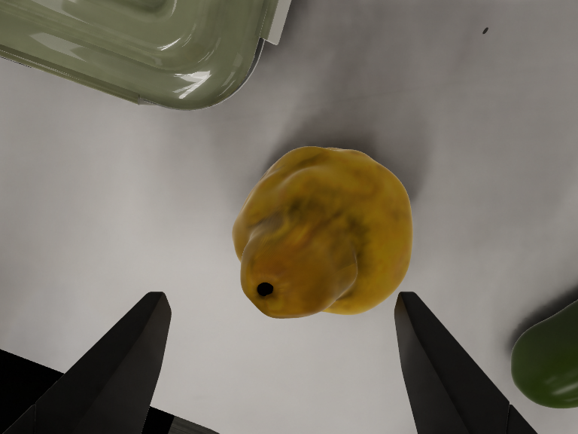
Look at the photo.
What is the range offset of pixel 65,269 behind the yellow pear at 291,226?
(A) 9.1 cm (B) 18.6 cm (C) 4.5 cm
(A) 9.1 cm
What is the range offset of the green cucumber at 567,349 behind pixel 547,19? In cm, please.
2.5 cm
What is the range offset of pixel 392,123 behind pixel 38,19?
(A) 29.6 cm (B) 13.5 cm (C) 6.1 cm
(C) 6.1 cm
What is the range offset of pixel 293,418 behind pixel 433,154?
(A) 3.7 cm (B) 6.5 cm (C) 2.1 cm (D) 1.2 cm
(B) 6.5 cm
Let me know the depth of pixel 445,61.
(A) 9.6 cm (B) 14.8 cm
(B) 14.8 cm
